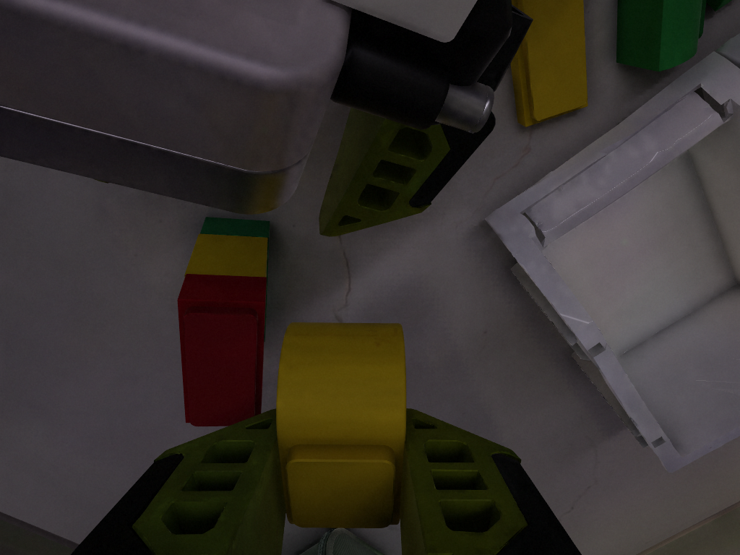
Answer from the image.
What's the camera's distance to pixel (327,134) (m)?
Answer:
0.233 m.
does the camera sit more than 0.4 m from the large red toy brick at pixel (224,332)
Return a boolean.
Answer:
False
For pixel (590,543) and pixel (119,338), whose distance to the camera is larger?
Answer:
Pixel (590,543).
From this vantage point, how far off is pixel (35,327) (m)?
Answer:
0.261 m.
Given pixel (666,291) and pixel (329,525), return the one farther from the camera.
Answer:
Pixel (666,291).
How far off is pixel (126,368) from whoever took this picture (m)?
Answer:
0.284 m.
